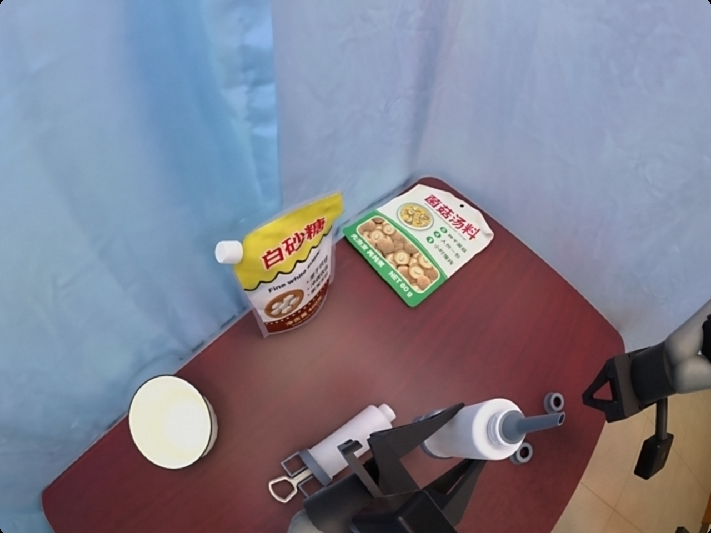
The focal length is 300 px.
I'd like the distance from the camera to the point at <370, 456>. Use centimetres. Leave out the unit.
34.4
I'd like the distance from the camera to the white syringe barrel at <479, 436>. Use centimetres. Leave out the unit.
16.3
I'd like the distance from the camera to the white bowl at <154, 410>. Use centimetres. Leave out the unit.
31.6
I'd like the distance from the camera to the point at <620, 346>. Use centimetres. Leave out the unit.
46.3
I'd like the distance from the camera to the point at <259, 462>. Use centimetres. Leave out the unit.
32.3
